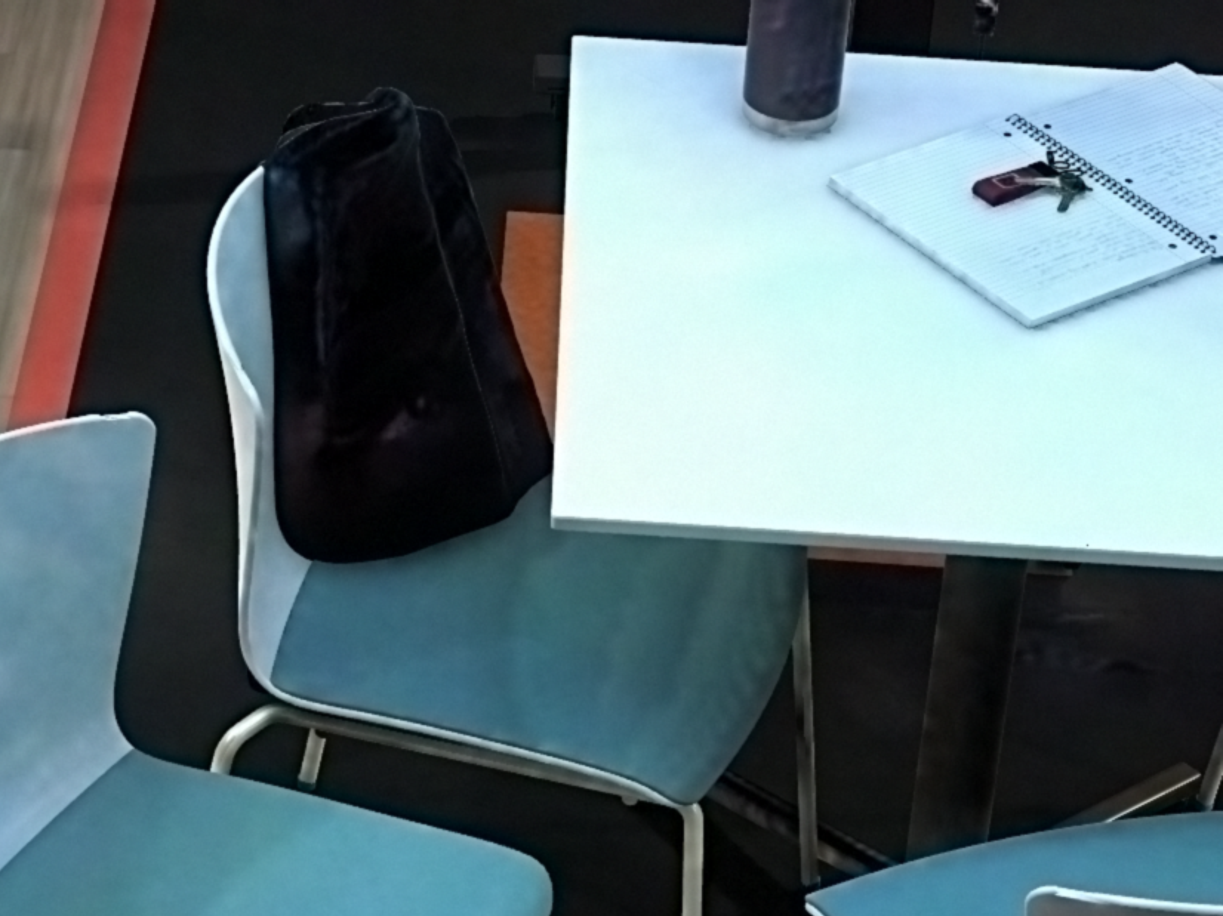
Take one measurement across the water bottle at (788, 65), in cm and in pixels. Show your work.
Physical size ≈ 8.6 cm
Opposite edges: (744, 61), (843, 71)
Apparent size = √((843 - 744)² + (71 - 61)²) = 100 px
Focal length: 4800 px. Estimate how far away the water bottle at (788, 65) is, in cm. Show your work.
Depth = focal length × physical size / apparent size = 4800 × 8.6 / 100 = 412.8 cm
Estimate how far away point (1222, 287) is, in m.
4.043
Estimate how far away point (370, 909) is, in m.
3.752
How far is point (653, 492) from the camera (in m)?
3.763
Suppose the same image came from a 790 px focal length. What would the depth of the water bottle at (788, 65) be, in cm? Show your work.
Depth = focal length × physical size / apparent size = 790 × 8.6 / 100 = 67.9 cm
